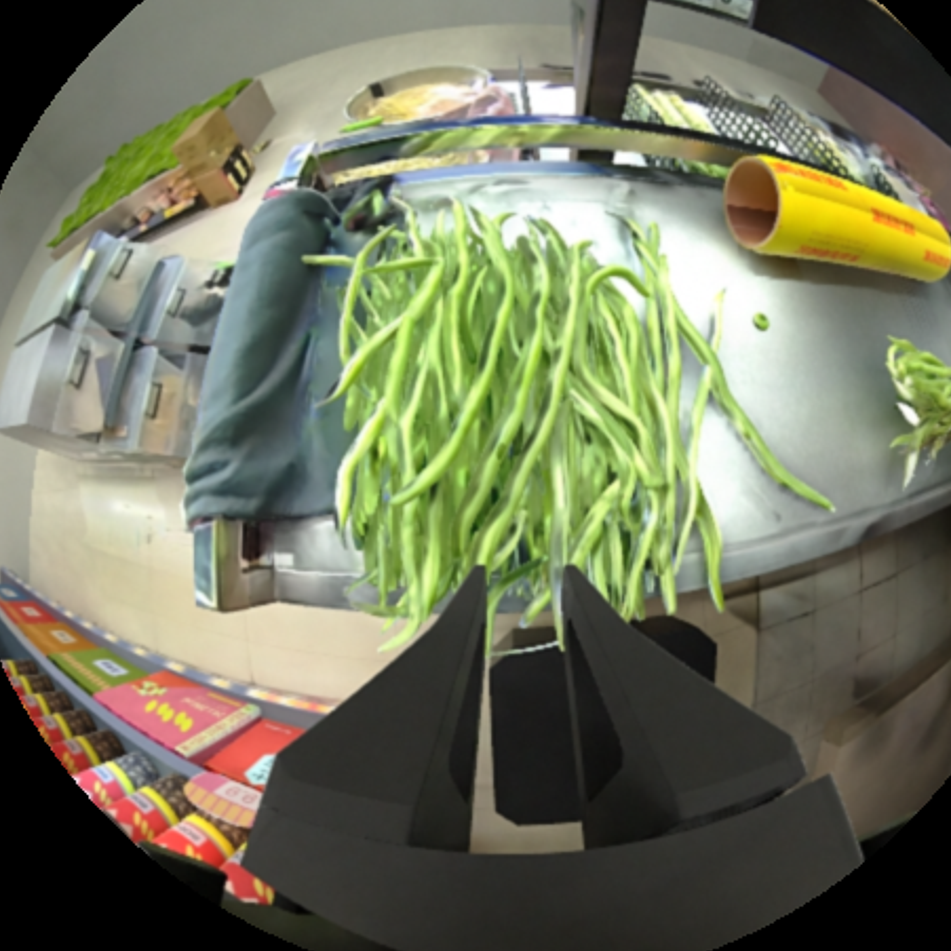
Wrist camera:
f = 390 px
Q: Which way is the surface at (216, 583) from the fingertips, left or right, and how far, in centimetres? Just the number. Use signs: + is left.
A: 17.1
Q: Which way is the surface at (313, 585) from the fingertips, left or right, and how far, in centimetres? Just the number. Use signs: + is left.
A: 13.4
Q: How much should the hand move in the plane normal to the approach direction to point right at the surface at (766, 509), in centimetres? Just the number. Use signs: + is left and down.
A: -17.5, 6.3
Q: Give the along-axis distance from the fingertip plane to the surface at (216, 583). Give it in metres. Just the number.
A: 0.037
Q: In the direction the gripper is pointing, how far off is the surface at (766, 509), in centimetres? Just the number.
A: 10.7
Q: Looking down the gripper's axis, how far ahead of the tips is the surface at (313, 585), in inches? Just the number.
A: 3.2
